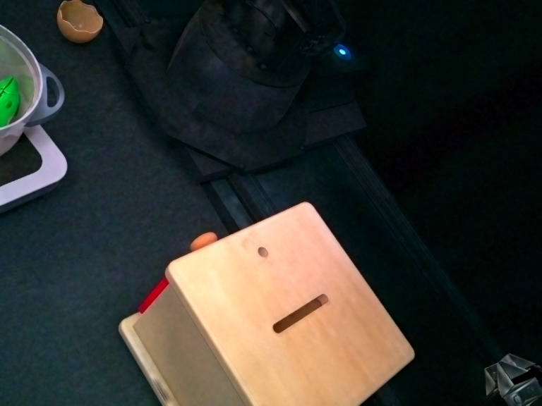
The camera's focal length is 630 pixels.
the camera and the brown egg shell at (78, 23) more than 400 mm apart? Write 1 for yes and 0 for no.
1
the camera and the wooden toy box at (290, 306) more than 800 mm apart? Write 1 for yes and 0 for no.
0
the camera and point (207, 294) more than 170 mm apart? Write 1 for yes and 0 for no.
1
the camera and point (241, 61) more than 300 mm apart? Write 1 for yes and 0 for no.
1
